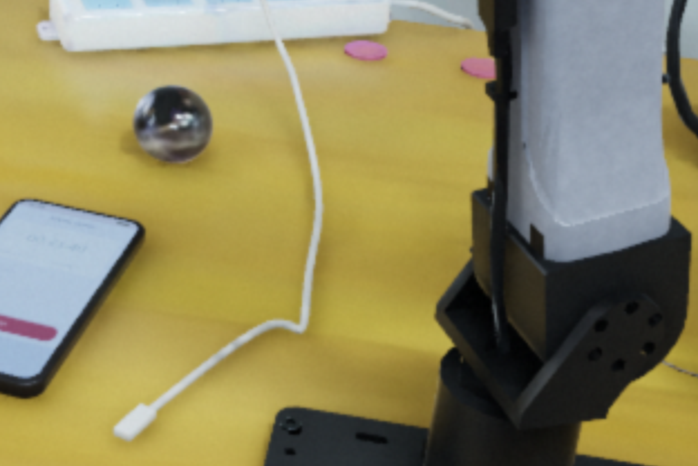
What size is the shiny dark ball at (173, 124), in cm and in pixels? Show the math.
Actual size ~ 4.8 cm
Edge pixels: (132, 124), (212, 124)
Apparent size = 212 - 132 = 80 px
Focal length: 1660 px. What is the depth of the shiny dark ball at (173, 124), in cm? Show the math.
Distance from the camera = focal length * actual size / apparent size = 1660 * 4.8 / 80 = 99.6 cm
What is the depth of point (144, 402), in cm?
78.9
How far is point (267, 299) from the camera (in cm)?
87.3
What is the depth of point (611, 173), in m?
0.626
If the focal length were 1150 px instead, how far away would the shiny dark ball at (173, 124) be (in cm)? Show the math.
Distance from the camera = focal length * actual size / apparent size = 1150 * 4.8 / 80 = 69.0 cm
